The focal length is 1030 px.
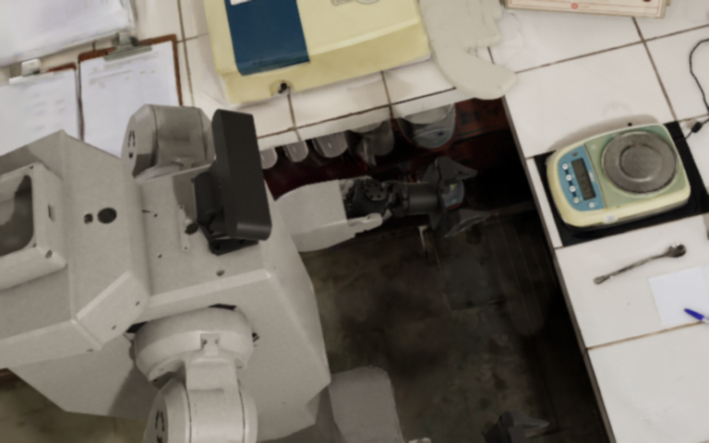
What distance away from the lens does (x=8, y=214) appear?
1.26 meters

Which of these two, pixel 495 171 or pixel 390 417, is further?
pixel 495 171

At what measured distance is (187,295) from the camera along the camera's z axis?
1271 mm

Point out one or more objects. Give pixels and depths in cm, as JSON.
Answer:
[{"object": "paper sheet", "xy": [673, 298], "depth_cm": 183.7}, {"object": "silver long spoon", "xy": [680, 248], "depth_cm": 187.7}, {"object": "weighing scale", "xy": [627, 158], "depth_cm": 190.5}]

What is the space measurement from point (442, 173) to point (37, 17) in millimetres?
1110

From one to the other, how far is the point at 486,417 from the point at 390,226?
56.9 centimetres

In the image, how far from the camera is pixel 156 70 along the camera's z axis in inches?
88.49

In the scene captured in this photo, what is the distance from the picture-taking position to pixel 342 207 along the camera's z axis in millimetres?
1800

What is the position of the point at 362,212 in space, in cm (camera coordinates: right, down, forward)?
(1.4, -1.5, 181.6)

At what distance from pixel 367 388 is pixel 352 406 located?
0.06 m

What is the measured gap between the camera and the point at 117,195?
4.132 ft

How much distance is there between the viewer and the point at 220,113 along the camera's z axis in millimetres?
1238

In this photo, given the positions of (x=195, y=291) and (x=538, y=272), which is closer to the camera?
(x=195, y=291)

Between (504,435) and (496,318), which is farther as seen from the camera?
(496,318)

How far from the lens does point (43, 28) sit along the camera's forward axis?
2.33 meters

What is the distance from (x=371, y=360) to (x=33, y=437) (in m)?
0.96

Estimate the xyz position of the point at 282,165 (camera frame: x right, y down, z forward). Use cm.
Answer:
(-18.2, -14.2, 261.0)

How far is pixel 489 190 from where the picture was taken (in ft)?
9.24
